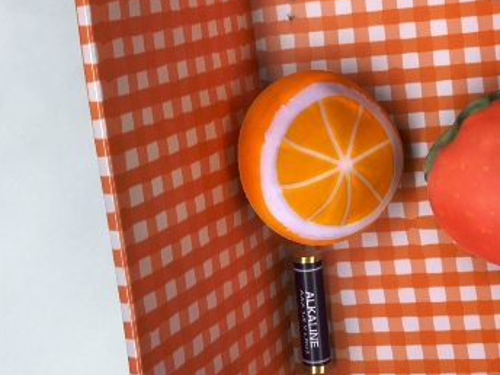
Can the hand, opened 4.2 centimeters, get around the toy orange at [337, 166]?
No
